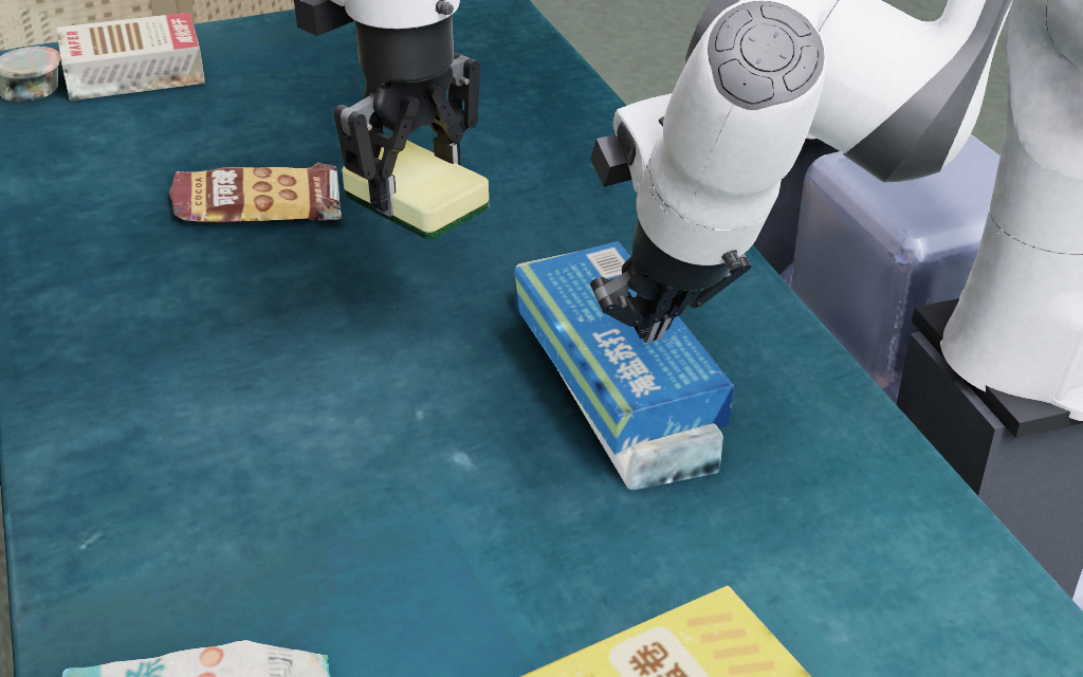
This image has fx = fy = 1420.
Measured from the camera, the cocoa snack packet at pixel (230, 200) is 4.6 feet away.
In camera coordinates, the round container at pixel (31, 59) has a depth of 5.4 feet.
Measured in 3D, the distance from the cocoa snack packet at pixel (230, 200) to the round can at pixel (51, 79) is 1.2 feet.
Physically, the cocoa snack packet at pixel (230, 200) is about 0.6 feet in length.
